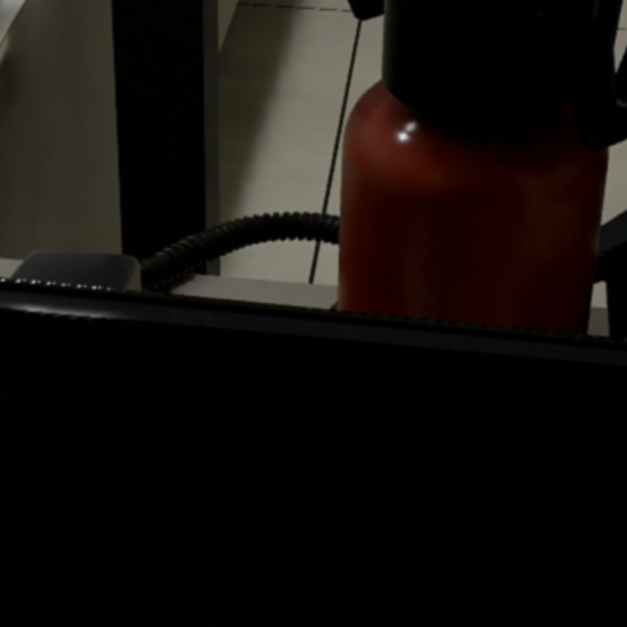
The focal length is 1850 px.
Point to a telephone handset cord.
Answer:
(156,265)

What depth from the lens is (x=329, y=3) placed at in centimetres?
184.5

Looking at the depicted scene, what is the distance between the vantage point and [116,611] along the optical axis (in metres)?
0.32

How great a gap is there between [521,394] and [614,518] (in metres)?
0.03

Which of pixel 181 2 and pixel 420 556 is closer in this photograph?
pixel 420 556

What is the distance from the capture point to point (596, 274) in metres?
0.59

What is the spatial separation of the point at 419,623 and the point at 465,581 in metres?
0.01

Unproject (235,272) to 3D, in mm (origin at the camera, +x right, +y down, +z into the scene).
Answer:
(-60, -31, 1429)

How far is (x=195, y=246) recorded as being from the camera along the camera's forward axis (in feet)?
2.40

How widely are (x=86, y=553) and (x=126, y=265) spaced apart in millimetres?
337

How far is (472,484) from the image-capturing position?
0.29 metres

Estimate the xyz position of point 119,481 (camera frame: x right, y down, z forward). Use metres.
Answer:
(-0.032, 0.027, 0.300)

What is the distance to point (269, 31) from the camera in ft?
5.87

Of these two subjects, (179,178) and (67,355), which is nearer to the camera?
(67,355)

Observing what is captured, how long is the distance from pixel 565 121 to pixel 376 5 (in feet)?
0.23

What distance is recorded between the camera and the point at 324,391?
0.29m

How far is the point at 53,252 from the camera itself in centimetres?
65.4

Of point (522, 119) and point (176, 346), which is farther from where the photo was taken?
point (522, 119)
